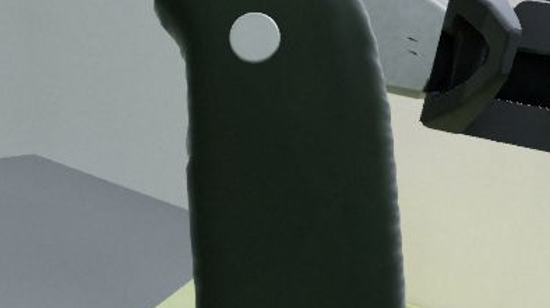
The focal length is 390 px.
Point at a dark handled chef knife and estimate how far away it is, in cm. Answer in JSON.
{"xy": [327, 201], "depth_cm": 5.6}
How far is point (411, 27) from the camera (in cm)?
29.9
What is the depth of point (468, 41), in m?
0.175
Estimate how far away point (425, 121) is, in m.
0.192
